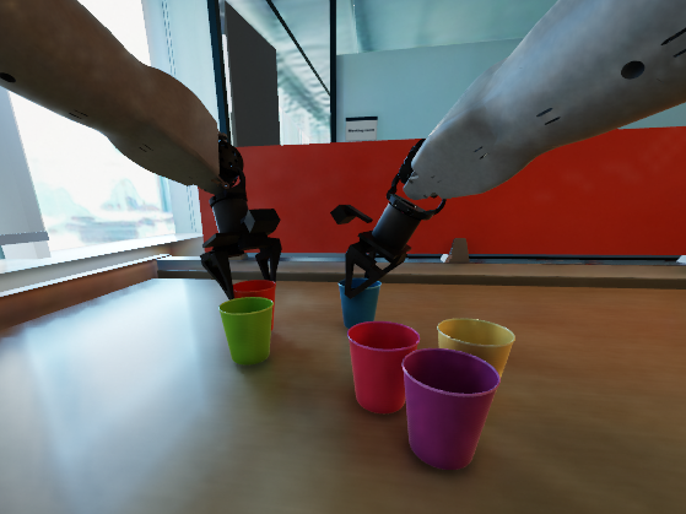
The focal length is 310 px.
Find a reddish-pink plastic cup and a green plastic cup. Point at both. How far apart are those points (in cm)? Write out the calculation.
Reddish-pink plastic cup: at (373, 385), depth ≈ 31.2 cm
Green plastic cup: at (243, 326), depth ≈ 40.4 cm
Offset in the image plane ≈ 16.4 cm
Depth offset = 40.4 − 31.2 = 9.2 cm
Total distance = √(offset in the image plane² + depth offset²) = √(16.4² + 9.2²) = 18.8 cm
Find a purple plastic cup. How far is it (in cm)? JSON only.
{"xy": [437, 412], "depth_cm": 23.5}
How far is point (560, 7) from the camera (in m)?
0.202
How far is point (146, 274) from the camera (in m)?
0.954
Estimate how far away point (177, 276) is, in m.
0.992
